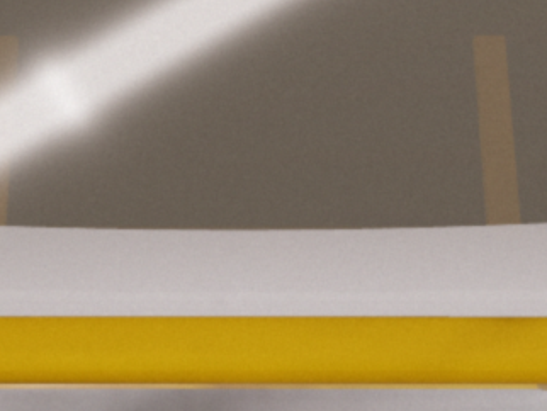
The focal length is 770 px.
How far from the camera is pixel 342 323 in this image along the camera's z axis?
7.6 centimetres

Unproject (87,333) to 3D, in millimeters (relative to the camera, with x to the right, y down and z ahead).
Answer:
(-18, 12, 75)

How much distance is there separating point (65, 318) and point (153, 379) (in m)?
0.010

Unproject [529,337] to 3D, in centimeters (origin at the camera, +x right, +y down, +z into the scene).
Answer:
(2.5, 1.3, 7.7)

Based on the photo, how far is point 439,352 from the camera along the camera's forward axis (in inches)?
3.01

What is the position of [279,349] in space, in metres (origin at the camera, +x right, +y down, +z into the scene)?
(0.000, 0.014, 0.076)

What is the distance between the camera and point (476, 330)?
77 millimetres

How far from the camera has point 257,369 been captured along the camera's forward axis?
0.076m

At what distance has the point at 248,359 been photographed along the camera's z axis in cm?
7.6

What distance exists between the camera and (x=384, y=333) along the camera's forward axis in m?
0.077

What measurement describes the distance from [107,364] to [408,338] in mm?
29

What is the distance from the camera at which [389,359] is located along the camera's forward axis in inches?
3.00

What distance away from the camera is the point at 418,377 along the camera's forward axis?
7.7 cm

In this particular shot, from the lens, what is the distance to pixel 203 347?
75 millimetres
